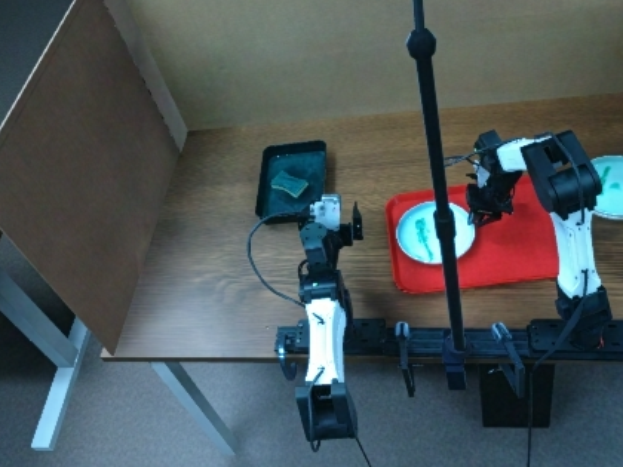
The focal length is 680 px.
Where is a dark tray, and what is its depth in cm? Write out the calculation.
Position in the image: (292, 159)
Edges: (259, 179), (324, 179)
Size in pixels = 324 - 259 = 65 px
True size: about 18.1 cm
Depth = focal length * true size / size in pixels = 680 * 18.1 / 65 = 189.4 cm
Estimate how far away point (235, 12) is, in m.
1.793
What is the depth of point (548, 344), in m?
1.367
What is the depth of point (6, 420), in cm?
246.4
